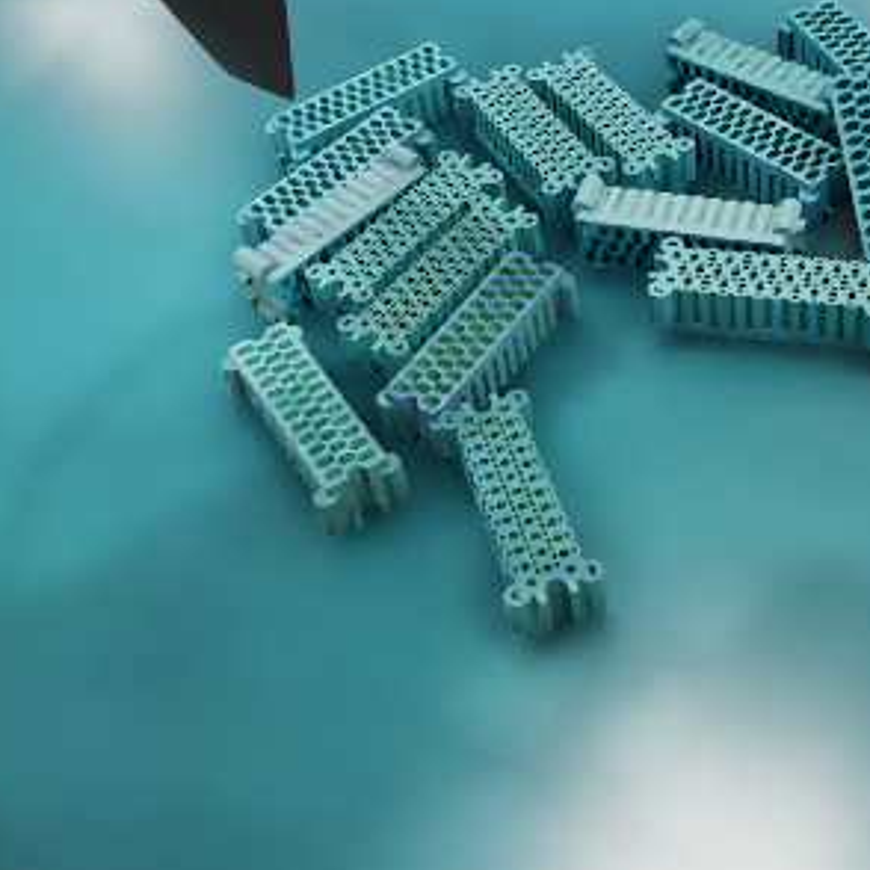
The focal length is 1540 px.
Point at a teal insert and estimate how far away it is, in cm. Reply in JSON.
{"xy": [460, 356], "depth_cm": 32.0}
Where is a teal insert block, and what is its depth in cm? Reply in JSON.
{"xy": [519, 492], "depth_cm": 29.5}
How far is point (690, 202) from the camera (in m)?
0.34
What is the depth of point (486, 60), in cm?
41.4
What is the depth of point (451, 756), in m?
0.27
